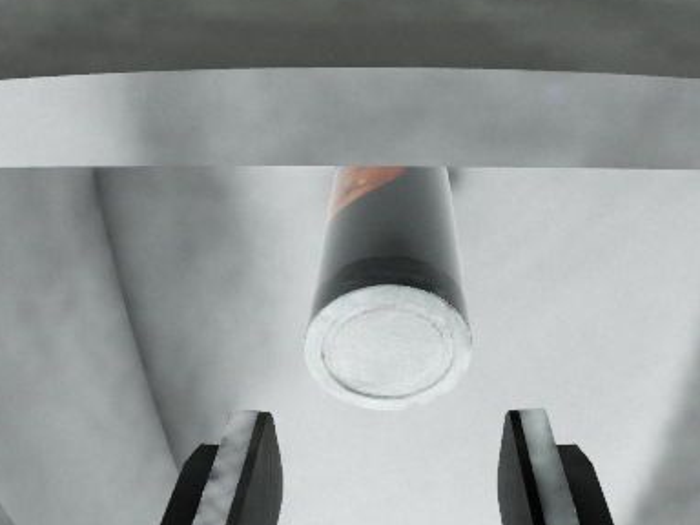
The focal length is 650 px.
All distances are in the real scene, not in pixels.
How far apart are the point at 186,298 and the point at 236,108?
0.184m

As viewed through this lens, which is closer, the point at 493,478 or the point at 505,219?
the point at 505,219

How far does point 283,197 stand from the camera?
23.8cm

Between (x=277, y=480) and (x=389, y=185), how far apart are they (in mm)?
98

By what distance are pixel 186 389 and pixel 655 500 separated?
0.272 m

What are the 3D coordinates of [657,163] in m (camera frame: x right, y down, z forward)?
(0.050, -0.015, 0.096)

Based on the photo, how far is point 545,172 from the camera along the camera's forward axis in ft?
0.743

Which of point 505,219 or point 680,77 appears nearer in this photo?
point 680,77

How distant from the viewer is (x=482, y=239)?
0.244 metres

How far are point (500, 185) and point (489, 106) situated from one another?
0.464 ft

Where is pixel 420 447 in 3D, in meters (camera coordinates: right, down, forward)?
(0.034, 0.092, 0.314)

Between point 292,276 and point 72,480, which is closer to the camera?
point 72,480

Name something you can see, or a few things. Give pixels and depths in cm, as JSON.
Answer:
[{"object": "small dark shaker", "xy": [427, 225], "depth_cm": 17.1}]

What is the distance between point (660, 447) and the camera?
1.026ft

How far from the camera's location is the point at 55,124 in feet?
0.324

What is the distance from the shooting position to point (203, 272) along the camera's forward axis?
0.260 meters

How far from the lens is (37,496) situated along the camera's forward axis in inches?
7.52

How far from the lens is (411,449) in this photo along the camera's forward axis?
315 millimetres
